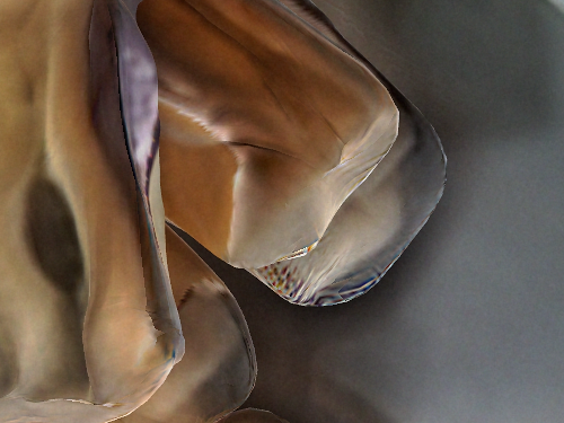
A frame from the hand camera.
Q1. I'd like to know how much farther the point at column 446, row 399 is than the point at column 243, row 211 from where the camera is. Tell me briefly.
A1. About 0.065 m.

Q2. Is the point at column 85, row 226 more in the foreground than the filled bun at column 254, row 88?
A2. Yes

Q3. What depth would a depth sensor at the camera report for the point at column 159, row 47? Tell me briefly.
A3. About 0.194 m.

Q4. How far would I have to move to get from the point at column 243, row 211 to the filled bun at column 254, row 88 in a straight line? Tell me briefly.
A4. That's roughly 0.027 m.

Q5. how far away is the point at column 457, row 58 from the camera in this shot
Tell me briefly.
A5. Approximately 0.288 m.

